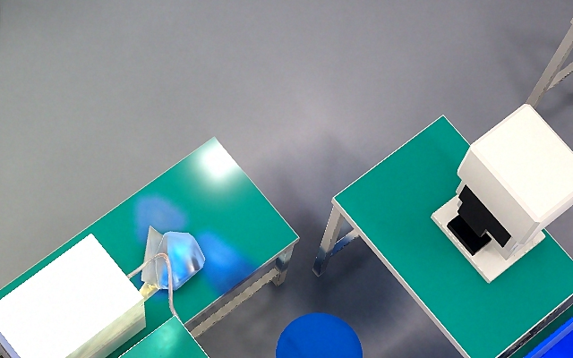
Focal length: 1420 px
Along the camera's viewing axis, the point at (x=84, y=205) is five hundred fifty-two centimetres out.
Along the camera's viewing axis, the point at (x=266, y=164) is five hundred sixty-four centimetres out.
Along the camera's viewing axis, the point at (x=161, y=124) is five hundred sixty-six centimetres out.
